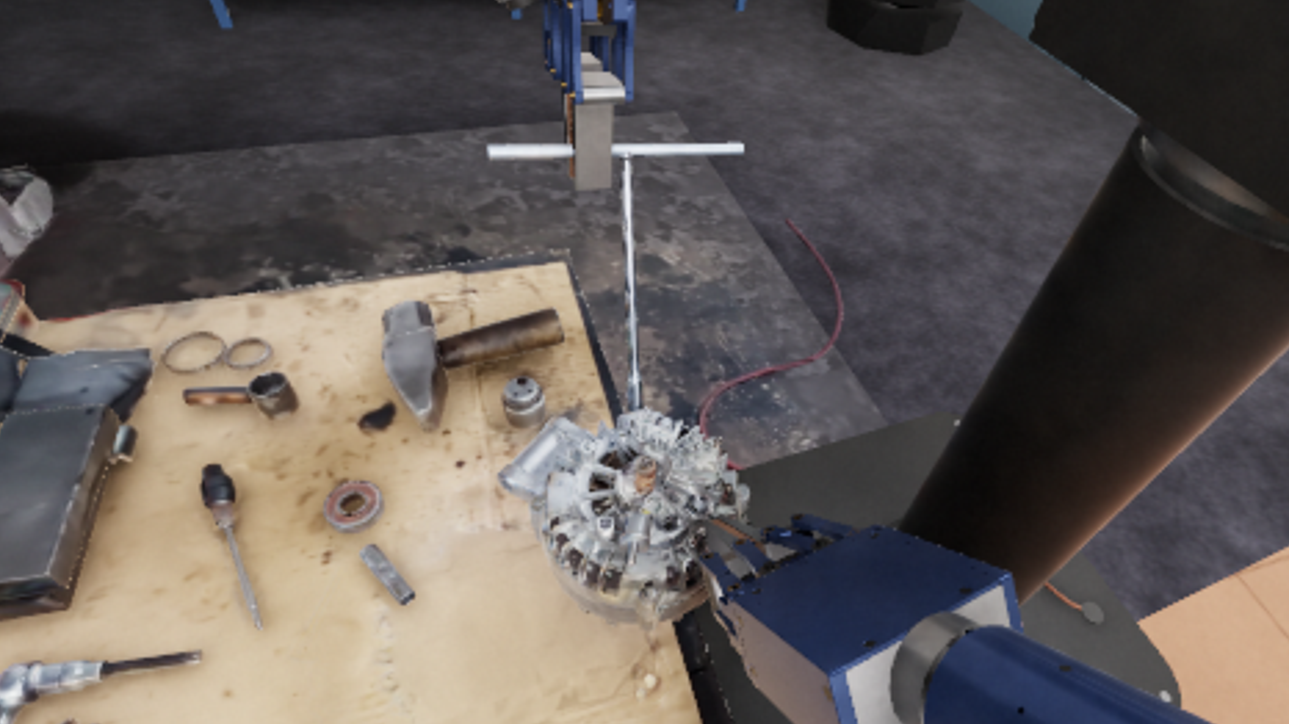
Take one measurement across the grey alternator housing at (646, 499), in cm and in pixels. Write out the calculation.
Actual size ≈ 12.8 cm
Edges: (547, 558), (726, 453)
Apparent size = √((726 - 547)² + (558 - 453)²) = 208 px
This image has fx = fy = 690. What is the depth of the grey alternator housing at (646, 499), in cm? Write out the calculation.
Depth = focal length × actual size / apparent size = 690 × 12.8 / 208 = 42.5 cm
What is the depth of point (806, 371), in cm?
161.6
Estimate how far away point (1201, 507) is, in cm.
151.9
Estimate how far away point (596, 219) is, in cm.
189.3
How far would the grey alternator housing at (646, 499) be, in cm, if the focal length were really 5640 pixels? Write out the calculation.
Depth = focal length × actual size / apparent size = 5640 × 12.8 / 208 = 347.1 cm
